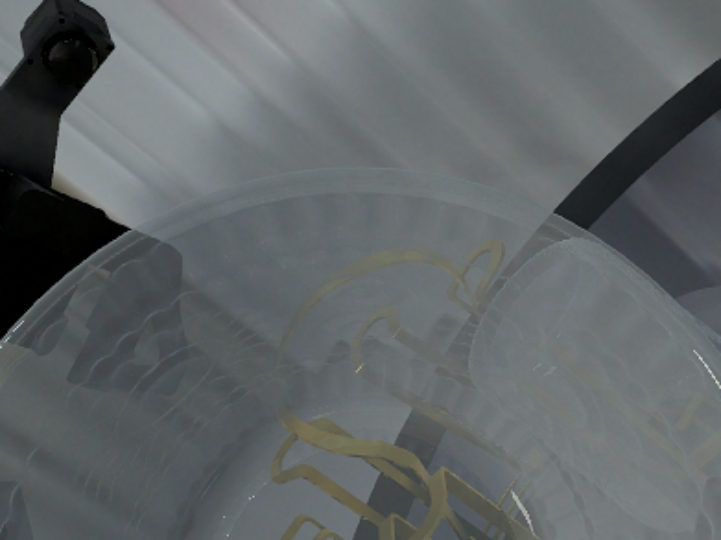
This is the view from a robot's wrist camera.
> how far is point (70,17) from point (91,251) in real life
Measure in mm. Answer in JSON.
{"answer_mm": 92}
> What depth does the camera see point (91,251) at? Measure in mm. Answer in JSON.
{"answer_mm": 378}
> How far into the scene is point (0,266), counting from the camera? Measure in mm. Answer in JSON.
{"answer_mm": 381}
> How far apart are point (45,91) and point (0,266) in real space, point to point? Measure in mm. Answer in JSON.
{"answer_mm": 73}
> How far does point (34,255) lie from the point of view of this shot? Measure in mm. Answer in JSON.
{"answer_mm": 388}
